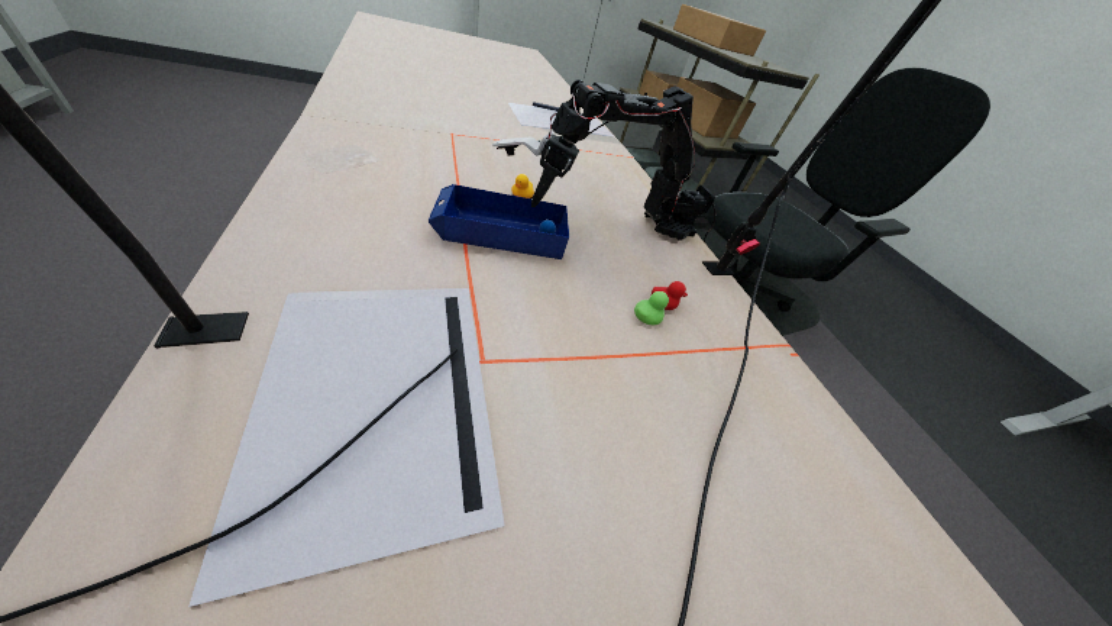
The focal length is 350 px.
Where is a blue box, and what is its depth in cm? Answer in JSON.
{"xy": [517, 229], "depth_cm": 54.0}
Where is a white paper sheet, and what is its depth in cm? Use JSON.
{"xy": [537, 113], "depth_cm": 107.6}
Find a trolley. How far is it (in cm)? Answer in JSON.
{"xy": [749, 65], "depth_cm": 164.1}
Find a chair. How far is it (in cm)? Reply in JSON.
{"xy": [943, 109], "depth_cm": 133.0}
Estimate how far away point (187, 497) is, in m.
0.27
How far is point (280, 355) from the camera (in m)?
0.36
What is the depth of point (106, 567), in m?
0.24
